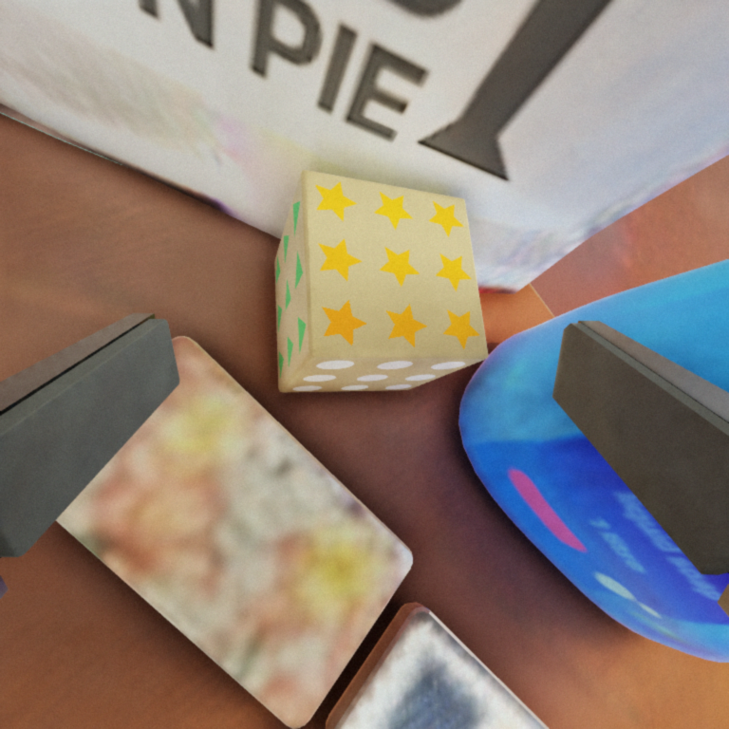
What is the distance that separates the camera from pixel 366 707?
116 millimetres

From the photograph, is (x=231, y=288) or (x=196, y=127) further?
(x=231, y=288)

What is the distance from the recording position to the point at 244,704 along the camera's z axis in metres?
0.118

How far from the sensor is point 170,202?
0.478ft

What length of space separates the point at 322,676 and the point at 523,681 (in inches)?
3.51

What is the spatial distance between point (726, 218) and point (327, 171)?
46.9 cm

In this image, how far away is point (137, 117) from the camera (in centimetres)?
12.3

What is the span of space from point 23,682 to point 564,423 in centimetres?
15.9

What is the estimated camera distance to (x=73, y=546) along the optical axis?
0.112m

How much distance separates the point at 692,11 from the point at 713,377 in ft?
0.233

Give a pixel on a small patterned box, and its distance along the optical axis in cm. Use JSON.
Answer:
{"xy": [173, 529], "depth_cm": 10.5}

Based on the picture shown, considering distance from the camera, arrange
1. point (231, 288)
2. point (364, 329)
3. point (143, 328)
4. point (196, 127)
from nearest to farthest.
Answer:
point (143, 328) < point (364, 329) < point (196, 127) < point (231, 288)

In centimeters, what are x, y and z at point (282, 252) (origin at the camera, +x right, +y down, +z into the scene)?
(-2.8, -3.9, 13.5)

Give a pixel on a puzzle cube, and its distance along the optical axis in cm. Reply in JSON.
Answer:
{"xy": [363, 327], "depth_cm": 10.1}

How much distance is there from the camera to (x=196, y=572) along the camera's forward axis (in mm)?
105

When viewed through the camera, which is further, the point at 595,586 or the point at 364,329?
the point at 595,586

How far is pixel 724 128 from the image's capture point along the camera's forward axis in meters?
0.104

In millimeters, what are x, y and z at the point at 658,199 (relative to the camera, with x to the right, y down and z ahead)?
(268, -150, 360)

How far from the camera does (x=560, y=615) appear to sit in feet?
0.529
